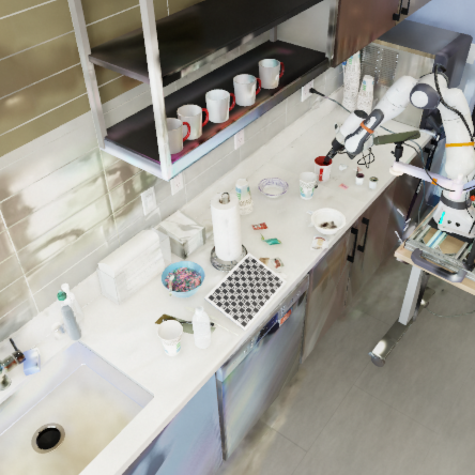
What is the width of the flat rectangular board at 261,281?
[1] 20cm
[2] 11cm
[1]
